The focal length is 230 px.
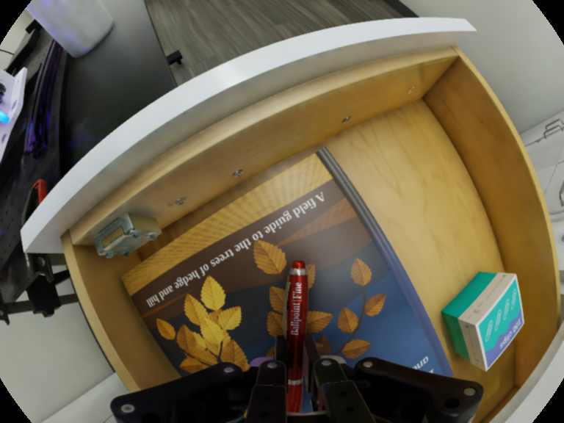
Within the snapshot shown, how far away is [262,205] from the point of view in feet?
0.496

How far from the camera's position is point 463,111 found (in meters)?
0.164

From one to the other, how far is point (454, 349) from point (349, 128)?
0.898 feet

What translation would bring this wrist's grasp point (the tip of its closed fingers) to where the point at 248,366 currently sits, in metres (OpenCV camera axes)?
(-0.032, 0.023, 0.007)

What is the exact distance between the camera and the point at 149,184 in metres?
0.112

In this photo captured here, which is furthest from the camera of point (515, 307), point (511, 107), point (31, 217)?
point (511, 107)

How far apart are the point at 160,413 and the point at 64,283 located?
128.3 cm

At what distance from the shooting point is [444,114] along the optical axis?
19.1 centimetres

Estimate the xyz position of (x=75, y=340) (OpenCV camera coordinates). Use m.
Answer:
(-0.953, 0.594, 0.602)

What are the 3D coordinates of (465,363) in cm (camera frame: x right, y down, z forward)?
(22.7, 18.7, 16.6)

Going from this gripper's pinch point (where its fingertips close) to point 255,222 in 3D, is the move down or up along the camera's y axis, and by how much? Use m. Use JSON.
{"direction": "up", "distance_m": 0.080}

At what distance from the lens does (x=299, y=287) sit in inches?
4.81

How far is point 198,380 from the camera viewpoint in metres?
0.067

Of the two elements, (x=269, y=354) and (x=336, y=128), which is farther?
(x=336, y=128)

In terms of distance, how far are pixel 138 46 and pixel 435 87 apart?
1.146ft

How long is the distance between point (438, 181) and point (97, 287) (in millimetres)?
316

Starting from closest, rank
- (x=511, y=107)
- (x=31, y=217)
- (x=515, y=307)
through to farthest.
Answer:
(x=31, y=217) < (x=515, y=307) < (x=511, y=107)

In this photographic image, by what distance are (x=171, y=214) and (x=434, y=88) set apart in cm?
29.5

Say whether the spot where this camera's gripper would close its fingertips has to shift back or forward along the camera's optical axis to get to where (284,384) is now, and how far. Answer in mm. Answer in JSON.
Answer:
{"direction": "back", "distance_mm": 58}

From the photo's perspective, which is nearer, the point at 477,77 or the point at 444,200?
the point at 477,77

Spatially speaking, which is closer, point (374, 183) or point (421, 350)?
point (421, 350)

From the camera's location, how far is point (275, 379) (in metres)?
0.072

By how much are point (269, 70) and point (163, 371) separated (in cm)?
21.3

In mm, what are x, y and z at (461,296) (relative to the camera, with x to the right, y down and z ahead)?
(187, 88, 171)

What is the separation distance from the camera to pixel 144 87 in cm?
17.2

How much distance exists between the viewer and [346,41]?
0.100 meters

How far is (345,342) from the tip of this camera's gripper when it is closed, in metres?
0.038
